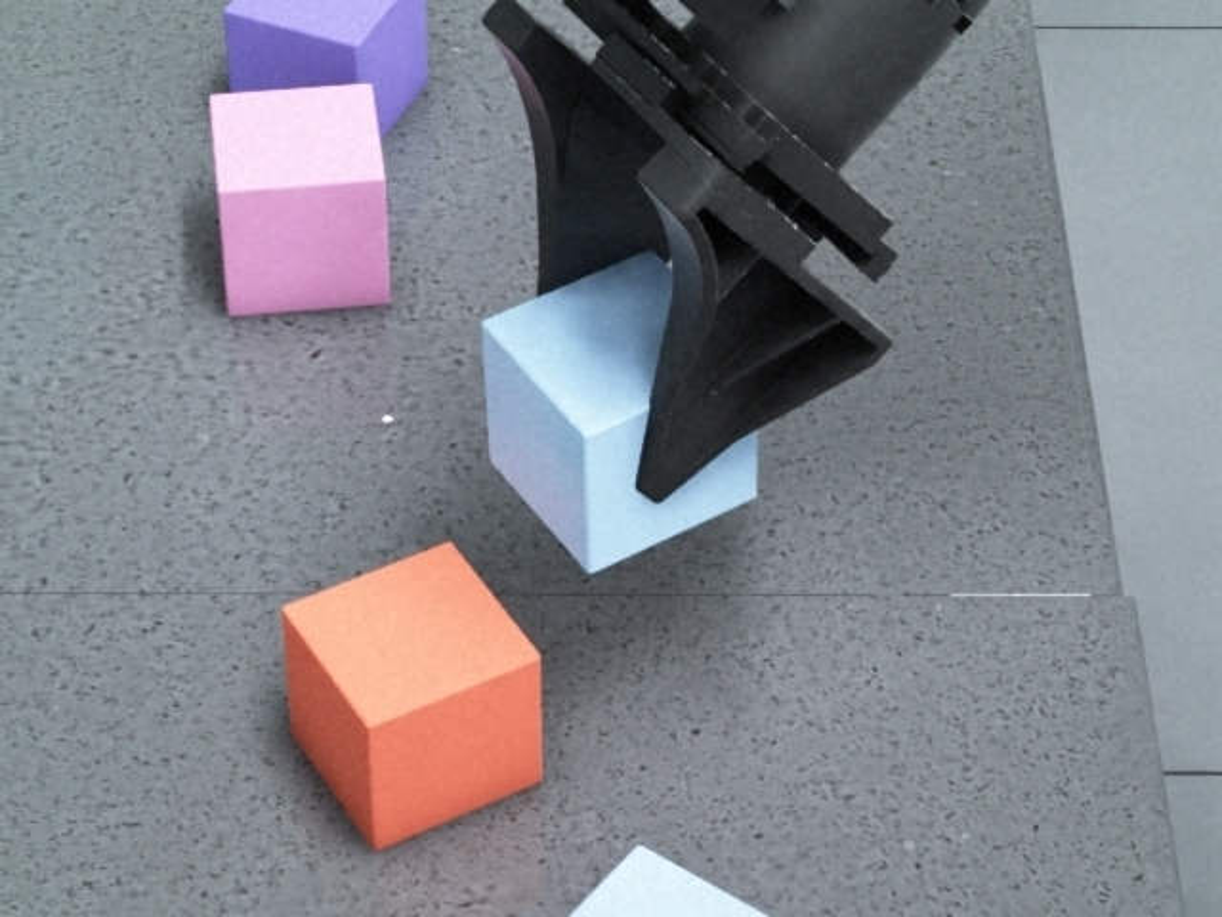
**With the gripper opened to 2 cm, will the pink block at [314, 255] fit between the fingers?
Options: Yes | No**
No

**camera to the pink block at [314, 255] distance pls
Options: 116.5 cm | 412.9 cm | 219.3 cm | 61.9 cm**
116.5 cm

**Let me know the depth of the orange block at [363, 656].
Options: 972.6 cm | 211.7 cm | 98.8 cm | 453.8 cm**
98.8 cm

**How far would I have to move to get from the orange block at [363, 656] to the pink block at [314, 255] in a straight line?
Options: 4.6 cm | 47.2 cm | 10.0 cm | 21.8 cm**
21.8 cm

